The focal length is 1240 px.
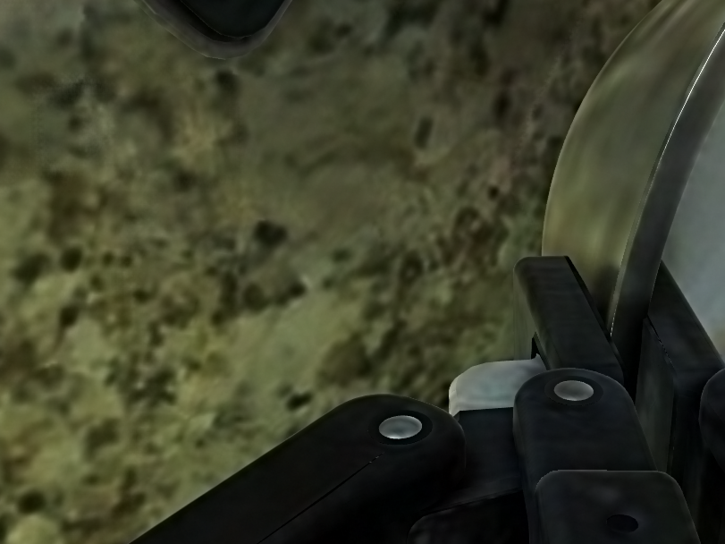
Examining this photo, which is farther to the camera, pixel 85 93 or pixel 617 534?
pixel 85 93

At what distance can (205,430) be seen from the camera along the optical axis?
21.5 cm

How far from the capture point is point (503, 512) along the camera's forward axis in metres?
0.120

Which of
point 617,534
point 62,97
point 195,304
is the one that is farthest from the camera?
point 195,304

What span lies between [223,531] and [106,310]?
0.100 m

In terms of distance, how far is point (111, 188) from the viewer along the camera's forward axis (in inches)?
7.55

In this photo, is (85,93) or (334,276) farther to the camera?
(334,276)

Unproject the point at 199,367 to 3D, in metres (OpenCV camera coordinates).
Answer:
(-0.027, 0.016, 0.210)

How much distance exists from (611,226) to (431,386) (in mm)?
84

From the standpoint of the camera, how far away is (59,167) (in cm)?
18.7

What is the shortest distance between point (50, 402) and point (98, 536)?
28 mm

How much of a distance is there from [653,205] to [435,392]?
104 millimetres

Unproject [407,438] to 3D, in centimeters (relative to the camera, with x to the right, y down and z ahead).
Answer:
(0.4, 1.6, 11.7)

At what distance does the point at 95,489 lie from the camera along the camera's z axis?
0.682ft

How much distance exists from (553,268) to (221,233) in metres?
0.065

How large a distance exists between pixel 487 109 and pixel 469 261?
0.095 ft

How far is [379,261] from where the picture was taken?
0.221 metres

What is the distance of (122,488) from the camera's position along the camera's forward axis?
210 mm

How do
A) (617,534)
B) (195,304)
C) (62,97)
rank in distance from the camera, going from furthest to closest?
(195,304) → (62,97) → (617,534)

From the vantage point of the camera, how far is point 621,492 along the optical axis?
99mm

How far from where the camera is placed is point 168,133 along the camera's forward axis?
0.635 feet

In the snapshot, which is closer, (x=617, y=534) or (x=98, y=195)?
(x=617, y=534)

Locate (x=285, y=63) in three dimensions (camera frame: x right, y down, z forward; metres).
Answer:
(-0.012, -0.033, 0.199)
